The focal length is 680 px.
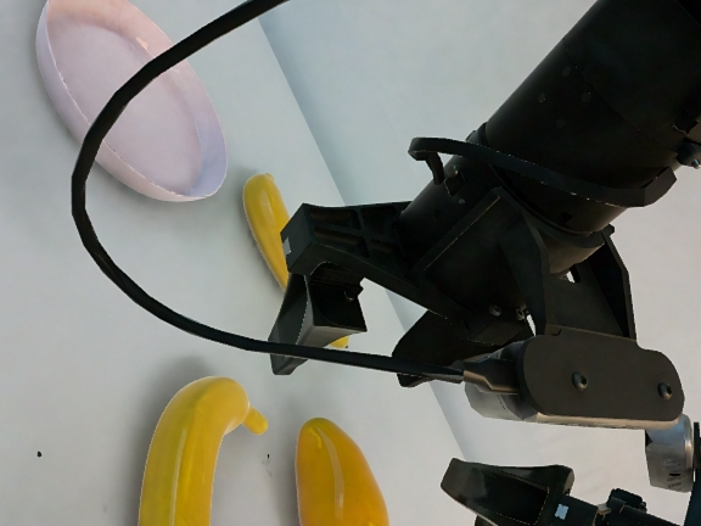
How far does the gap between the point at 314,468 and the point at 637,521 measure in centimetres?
20.2

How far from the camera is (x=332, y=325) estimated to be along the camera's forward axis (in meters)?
0.257

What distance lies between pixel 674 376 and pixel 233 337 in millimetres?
159

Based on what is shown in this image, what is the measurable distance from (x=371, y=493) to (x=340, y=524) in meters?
0.033

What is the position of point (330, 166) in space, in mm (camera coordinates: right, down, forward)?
(-25, -120, 846)

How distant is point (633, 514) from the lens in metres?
0.408

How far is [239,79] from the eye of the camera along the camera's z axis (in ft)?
2.382

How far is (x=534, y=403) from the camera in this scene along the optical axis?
204 mm

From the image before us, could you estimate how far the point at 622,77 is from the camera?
0.672 ft

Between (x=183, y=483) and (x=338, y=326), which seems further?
(x=183, y=483)

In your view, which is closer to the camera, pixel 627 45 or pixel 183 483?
pixel 627 45

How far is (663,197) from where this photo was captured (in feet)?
2.363

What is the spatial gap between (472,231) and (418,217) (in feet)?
0.100

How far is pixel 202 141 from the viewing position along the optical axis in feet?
1.922

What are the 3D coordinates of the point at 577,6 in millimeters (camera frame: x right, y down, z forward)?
(237, -268, 730)

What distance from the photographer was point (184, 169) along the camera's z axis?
546 millimetres

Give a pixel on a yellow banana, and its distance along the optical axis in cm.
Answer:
(167,469), 35.5 cm

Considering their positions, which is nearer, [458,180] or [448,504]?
[458,180]
